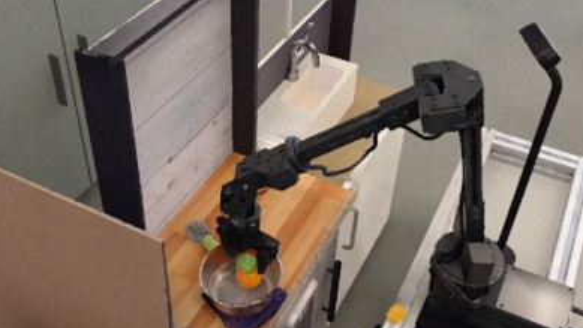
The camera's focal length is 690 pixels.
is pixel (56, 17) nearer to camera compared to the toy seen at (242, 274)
No
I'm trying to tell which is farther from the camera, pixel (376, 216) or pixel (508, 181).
Pixel (376, 216)
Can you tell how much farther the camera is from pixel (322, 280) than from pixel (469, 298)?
0.32 m
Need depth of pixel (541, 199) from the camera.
1.28 m
